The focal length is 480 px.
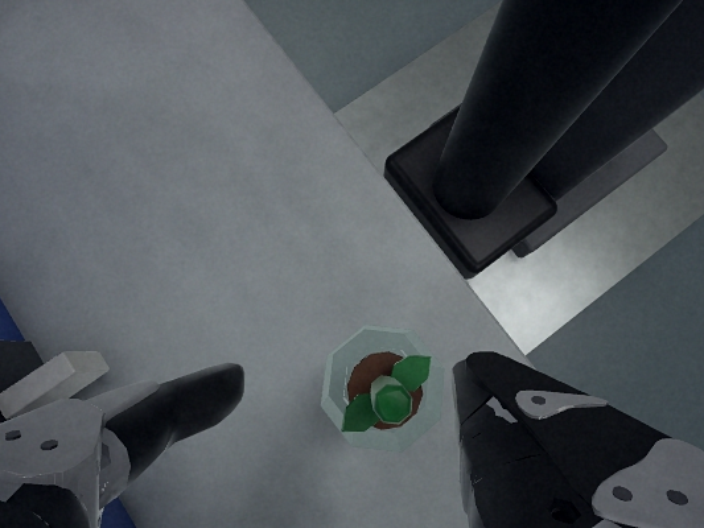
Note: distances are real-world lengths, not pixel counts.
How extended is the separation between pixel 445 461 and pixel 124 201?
0.201m

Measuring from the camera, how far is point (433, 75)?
103.8cm

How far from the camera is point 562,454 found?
0.068m

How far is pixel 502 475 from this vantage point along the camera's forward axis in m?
0.066

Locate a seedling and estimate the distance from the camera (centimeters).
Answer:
(387,399), 12.4 centimeters

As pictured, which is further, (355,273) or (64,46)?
(64,46)

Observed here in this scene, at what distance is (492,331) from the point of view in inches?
8.98

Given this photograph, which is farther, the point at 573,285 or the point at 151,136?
the point at 573,285

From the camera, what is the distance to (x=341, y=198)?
9.51 inches

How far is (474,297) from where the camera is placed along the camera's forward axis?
0.759 ft

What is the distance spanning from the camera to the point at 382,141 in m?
1.013

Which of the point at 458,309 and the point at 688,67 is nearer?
the point at 458,309

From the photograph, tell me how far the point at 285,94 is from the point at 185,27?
6.8cm

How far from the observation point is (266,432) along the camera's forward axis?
0.222 m

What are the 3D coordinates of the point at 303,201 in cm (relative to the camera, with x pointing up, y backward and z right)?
(3.2, -24.2, -2.4)

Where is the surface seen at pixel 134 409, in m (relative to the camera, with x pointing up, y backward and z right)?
(-0.024, -0.080, -0.036)

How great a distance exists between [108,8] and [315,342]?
21.2 cm

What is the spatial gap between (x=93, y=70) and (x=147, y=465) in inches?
9.71
